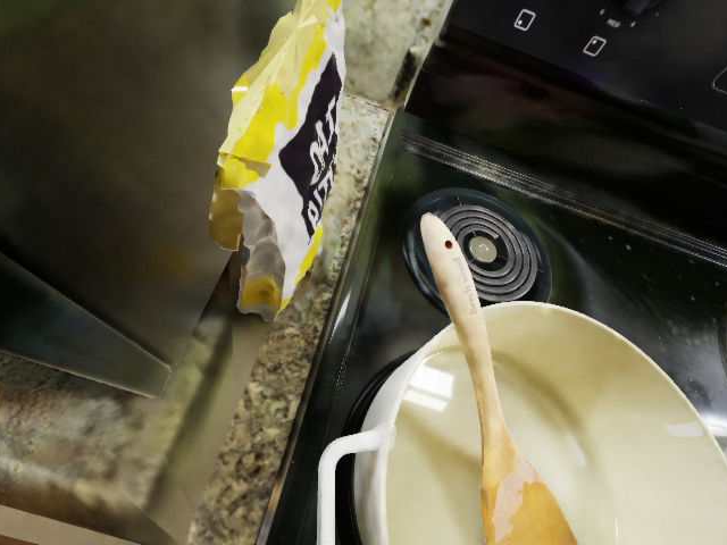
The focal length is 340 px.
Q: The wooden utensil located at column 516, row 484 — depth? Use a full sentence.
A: The wooden utensil located at column 516, row 484 is at a depth of 270mm.
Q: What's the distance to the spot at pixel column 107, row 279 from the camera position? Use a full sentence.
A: The distance from the camera to the spot at pixel column 107, row 279 is 165mm.
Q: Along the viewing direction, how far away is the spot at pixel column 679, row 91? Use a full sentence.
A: By my estimate, the spot at pixel column 679, row 91 is 359mm from the camera.
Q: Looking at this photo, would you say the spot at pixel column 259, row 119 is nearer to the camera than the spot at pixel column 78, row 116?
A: No.
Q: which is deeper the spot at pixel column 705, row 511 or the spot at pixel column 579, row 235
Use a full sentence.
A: Comparing how far the spot at pixel column 705, row 511 and the spot at pixel column 579, row 235 are from the camera, the farther is the spot at pixel column 579, row 235.
